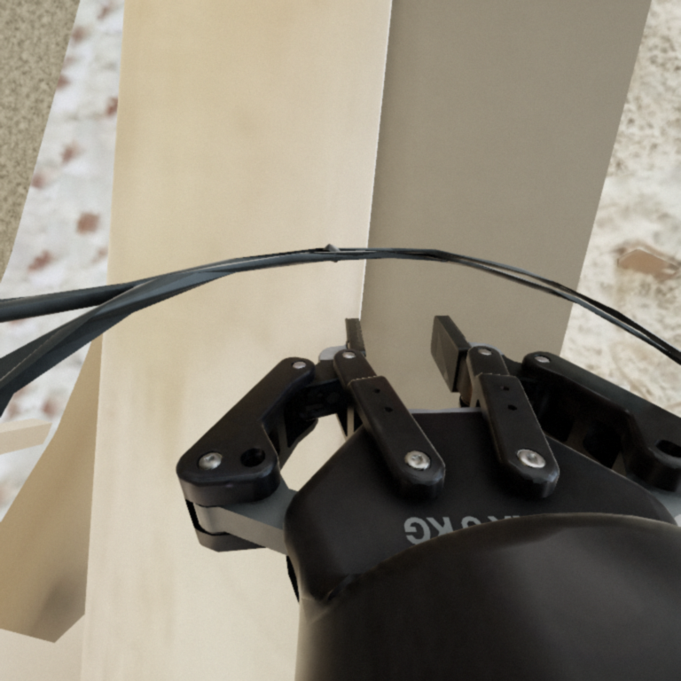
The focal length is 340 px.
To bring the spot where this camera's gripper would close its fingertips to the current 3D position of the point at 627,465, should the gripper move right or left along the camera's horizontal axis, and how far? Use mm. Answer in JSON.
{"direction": "right", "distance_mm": 48}

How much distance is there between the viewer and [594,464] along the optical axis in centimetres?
8.1

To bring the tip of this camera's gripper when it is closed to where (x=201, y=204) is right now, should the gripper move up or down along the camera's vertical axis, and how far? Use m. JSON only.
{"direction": "up", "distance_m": 0.078}

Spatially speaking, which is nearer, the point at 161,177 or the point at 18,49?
the point at 161,177

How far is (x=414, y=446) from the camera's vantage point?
78 mm

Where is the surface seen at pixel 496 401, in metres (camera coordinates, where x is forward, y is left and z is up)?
(0.093, -0.043, -0.017)

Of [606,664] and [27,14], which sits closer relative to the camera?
[606,664]

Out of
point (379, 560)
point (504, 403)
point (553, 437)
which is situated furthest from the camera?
point (553, 437)

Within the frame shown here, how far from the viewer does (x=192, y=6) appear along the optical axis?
0.197m

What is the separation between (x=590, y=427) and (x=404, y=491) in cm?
7.3

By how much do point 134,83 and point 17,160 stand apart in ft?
4.749

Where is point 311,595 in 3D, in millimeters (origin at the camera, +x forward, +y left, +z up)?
(57, 5, -43)

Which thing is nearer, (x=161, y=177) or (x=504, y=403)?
(x=504, y=403)

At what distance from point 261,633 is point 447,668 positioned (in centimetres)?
24.0

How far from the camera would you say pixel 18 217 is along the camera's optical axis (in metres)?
1.163

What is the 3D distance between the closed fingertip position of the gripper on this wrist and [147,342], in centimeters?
15.0

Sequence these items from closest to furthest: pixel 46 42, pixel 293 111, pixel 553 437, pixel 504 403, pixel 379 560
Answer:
pixel 379 560
pixel 504 403
pixel 553 437
pixel 293 111
pixel 46 42

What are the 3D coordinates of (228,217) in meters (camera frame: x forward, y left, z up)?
(0.200, 0.067, 0.073)

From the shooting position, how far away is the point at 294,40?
194 mm

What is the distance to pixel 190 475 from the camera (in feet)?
0.251

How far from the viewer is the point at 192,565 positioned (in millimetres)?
211

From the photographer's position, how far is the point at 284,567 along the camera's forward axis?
0.207 metres

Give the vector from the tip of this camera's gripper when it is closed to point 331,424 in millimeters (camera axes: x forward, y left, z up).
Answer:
(28, 34, -53)

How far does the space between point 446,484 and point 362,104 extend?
20.4 centimetres

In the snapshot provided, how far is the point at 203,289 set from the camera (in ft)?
0.666

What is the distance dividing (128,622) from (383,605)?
26.9cm

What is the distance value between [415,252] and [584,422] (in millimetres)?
76
